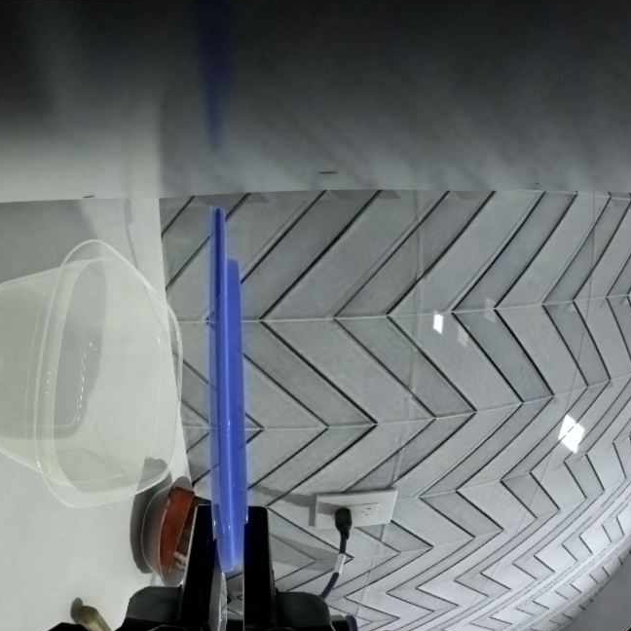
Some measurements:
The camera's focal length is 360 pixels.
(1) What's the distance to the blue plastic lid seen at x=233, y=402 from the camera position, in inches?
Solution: 3.5 in
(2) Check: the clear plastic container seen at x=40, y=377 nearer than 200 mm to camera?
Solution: yep
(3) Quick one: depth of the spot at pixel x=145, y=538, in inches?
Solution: 10.9 in
